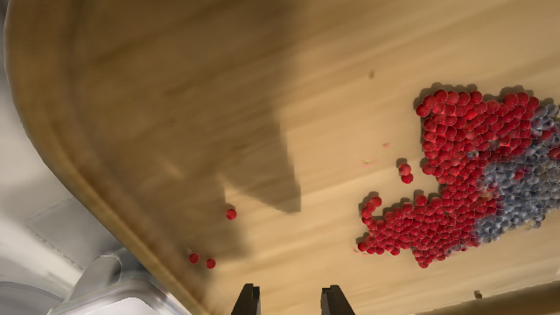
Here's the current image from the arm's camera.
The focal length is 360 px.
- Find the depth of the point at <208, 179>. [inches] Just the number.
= 5
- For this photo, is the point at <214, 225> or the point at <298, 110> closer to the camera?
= point at <298, 110>
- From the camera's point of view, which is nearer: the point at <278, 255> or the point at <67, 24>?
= point at <67, 24>
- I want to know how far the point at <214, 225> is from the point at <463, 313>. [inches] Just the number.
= 5
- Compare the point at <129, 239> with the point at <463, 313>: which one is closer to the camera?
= point at <129, 239>
